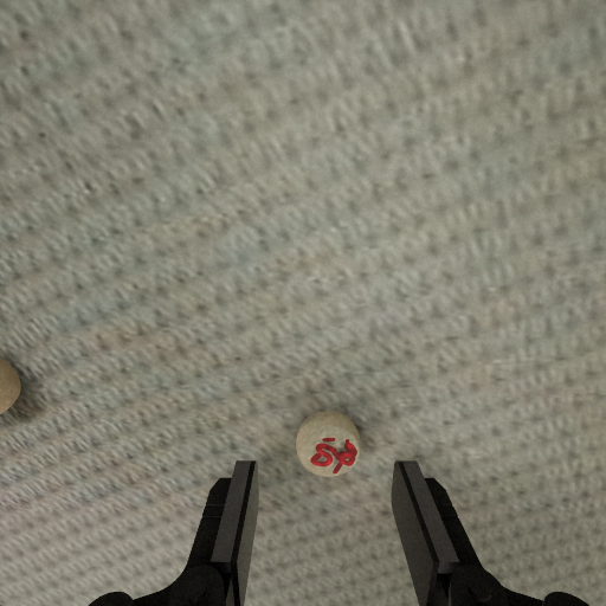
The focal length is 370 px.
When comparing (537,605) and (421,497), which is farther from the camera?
(421,497)

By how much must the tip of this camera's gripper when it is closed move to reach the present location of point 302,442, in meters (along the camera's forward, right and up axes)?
(0.011, -0.008, 0.012)

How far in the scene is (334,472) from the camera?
0.462 ft

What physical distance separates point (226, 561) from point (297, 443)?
52 mm

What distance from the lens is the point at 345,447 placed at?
13.7 centimetres

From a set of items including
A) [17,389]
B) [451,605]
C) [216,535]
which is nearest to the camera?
[451,605]

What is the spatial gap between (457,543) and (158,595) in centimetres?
7.8

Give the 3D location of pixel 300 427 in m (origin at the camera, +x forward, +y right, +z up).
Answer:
(0.144, -0.001, -0.049)

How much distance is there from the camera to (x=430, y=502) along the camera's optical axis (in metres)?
0.108

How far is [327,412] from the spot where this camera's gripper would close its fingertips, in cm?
2.7

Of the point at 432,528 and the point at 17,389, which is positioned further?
the point at 17,389

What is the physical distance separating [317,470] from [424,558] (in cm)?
5.1

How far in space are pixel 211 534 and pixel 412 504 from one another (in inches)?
2.29

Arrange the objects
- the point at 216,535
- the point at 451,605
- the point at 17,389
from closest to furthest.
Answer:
the point at 451,605 → the point at 216,535 → the point at 17,389

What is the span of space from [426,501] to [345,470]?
1.52 inches

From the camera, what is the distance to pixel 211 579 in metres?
0.086

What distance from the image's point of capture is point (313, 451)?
138mm

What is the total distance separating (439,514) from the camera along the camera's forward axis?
109 mm

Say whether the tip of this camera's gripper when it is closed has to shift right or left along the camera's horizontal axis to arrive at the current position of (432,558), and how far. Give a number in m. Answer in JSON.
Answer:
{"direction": "right", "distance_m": 0.025}

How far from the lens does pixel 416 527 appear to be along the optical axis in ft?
0.342

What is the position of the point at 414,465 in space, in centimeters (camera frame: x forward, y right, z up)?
(12.2, 3.7, -5.4)

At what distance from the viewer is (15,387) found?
0.449 ft

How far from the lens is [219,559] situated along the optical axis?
0.301 ft

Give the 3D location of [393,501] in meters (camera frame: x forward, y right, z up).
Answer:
(0.129, 0.032, -0.070)

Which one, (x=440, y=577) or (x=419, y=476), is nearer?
(x=440, y=577)
